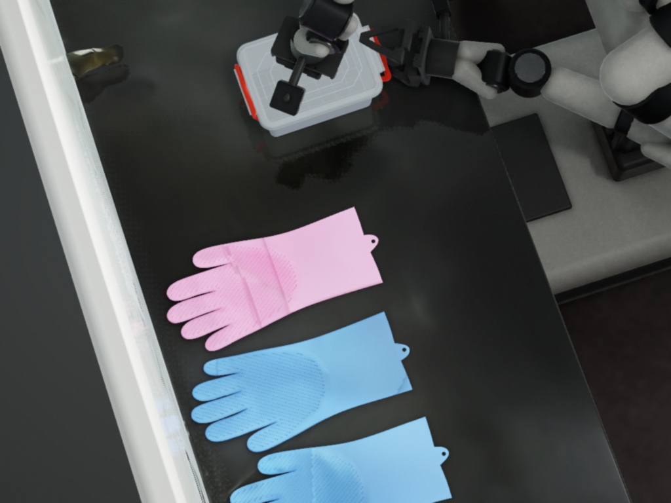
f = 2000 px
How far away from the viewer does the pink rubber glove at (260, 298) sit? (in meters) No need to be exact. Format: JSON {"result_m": 3.0}
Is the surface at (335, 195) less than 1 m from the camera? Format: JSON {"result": false}
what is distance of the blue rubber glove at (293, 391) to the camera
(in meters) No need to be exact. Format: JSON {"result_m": 3.0}
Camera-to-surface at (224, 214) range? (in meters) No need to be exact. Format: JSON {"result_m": 3.1}
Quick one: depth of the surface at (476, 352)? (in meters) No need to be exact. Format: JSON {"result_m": 3.0}
